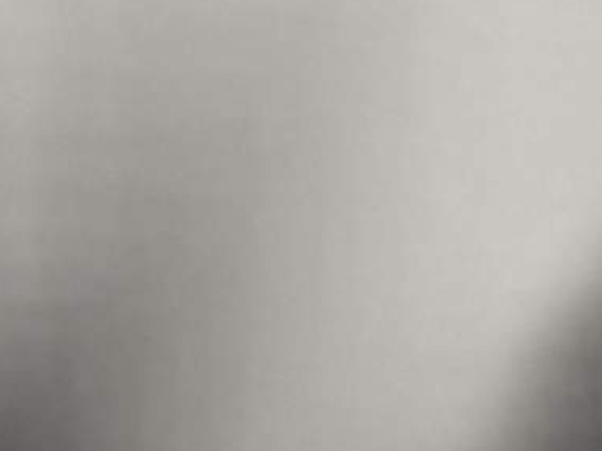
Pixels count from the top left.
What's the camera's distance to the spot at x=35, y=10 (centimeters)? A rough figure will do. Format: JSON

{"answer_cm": 15}

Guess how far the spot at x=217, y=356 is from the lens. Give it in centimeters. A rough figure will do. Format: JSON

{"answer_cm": 15}

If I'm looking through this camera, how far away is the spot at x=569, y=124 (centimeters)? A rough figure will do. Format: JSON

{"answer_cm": 14}

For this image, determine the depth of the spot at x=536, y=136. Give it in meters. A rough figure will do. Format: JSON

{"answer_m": 0.14}

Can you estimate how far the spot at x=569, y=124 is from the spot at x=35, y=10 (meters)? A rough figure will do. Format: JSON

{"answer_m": 0.04}

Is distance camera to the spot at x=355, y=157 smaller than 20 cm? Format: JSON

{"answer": true}

